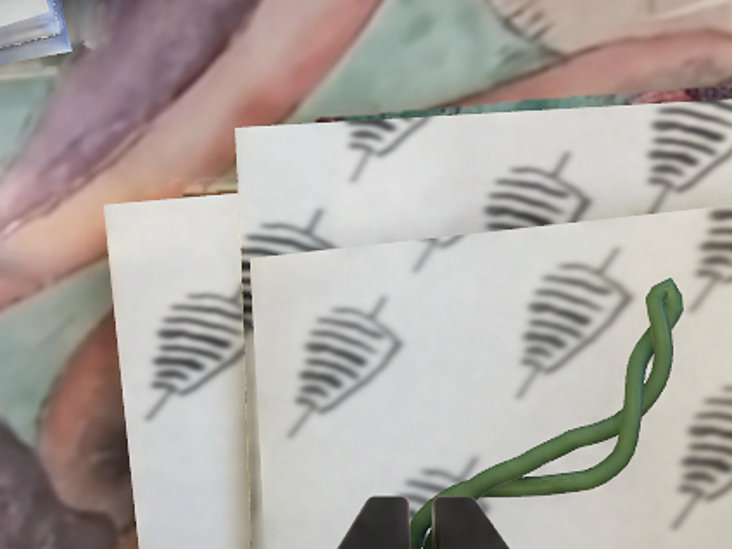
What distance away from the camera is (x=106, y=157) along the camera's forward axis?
254 mm

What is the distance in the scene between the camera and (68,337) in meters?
0.249

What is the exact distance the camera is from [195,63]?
257mm

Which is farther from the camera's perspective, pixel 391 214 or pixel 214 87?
pixel 214 87

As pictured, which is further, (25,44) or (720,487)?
(25,44)

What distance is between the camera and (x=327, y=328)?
0.742 feet

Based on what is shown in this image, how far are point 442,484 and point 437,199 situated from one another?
0.185 ft

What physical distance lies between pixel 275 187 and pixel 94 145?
4.5 cm

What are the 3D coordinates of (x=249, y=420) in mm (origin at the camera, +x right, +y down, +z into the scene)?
(-23, 28, 229)

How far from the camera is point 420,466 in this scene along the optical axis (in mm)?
217

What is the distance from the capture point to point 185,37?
25.8 centimetres

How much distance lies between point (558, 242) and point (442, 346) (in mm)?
29

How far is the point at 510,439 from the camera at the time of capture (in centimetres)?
21.5

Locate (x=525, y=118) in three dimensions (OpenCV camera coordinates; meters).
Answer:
(0.032, -0.032, 0.236)

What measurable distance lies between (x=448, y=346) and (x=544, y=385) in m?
0.019

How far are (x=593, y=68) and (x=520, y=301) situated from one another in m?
0.064

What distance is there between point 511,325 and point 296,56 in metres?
0.081

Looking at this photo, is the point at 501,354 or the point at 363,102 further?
the point at 363,102

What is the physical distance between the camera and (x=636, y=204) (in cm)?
23.0

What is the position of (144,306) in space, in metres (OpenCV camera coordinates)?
(-0.044, 0.006, 0.236)

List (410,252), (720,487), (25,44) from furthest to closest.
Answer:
(25,44) → (410,252) → (720,487)

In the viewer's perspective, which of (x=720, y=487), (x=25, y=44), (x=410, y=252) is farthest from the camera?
(x=25, y=44)

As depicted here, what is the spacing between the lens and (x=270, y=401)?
0.741 ft
